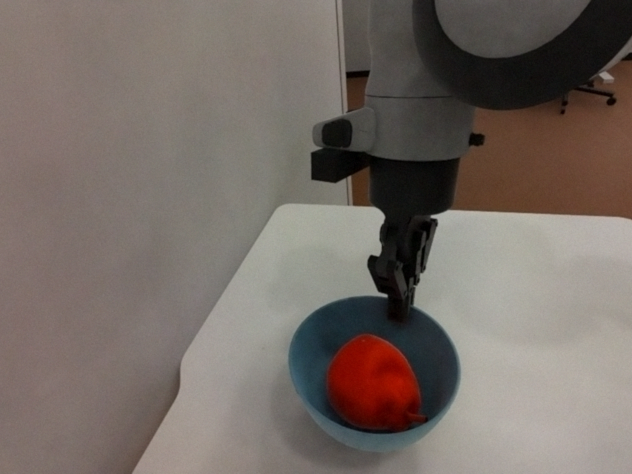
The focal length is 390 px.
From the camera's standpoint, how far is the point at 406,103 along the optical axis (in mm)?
294

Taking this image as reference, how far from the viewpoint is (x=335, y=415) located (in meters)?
0.381

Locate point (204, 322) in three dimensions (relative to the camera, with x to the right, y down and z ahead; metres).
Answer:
(-0.158, 0.121, 0.549)

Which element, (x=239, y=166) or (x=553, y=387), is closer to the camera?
(x=553, y=387)

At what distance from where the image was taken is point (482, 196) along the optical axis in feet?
7.070

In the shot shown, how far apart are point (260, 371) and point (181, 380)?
98 mm

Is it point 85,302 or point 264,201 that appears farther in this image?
point 264,201

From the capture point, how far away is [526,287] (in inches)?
21.65

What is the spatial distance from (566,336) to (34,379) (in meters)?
0.546

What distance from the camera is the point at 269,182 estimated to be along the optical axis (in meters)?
0.750

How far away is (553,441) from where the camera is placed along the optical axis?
1.260ft

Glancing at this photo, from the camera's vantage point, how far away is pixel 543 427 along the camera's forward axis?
0.395m

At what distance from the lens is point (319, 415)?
31.2cm

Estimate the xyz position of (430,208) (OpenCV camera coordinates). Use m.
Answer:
(0.093, -0.023, 0.330)

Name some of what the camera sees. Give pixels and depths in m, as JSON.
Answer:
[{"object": "red round fruit", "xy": [353, 388], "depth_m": 0.342}]

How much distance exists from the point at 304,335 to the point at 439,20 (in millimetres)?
297

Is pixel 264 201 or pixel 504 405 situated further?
pixel 264 201

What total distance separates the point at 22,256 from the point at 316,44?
2.889ft
